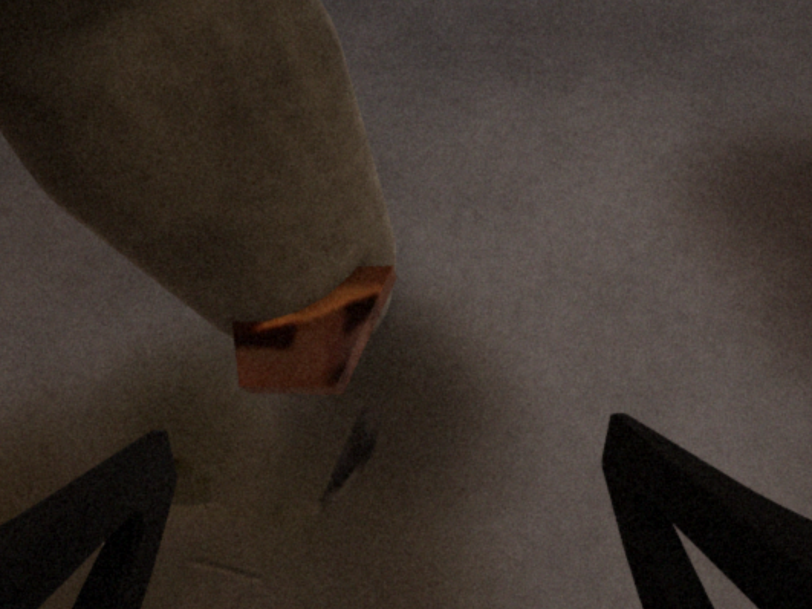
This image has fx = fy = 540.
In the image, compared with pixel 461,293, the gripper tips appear lower.
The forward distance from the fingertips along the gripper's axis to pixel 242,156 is 0.246 m.
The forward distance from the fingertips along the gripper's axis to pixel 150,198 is 0.234 m.
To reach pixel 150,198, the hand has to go left.
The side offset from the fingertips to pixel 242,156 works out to 0.094 m left.
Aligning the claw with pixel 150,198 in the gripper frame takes 0.150 m left and 0.027 m down.
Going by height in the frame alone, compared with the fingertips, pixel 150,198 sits higher.
